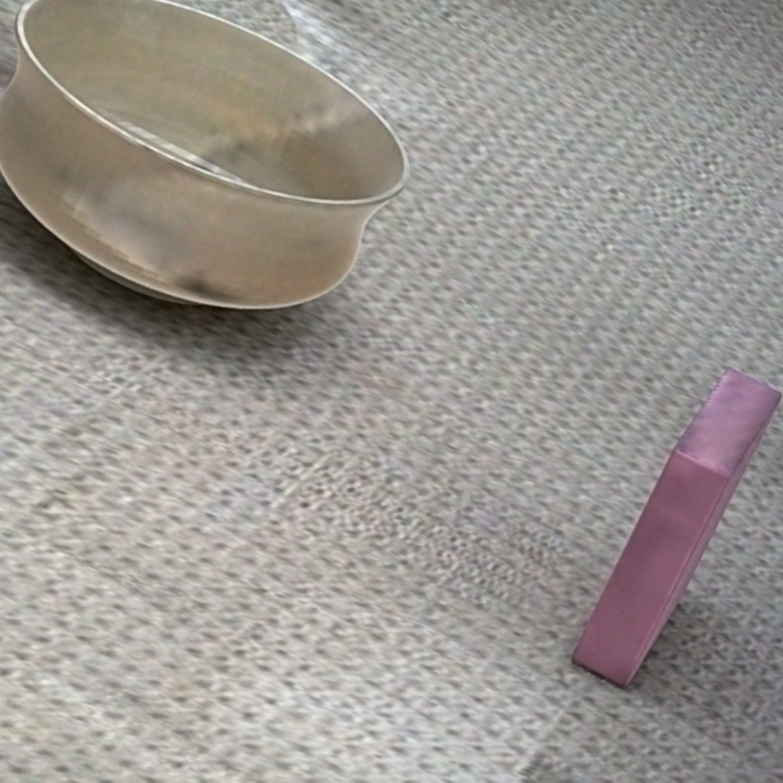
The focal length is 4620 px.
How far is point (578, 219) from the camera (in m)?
1.48
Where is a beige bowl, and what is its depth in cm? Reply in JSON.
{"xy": [196, 164], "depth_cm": 135.7}
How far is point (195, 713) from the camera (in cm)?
109.9
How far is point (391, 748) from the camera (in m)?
1.12
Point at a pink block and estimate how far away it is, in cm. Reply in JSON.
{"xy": [698, 499], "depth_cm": 117.5}
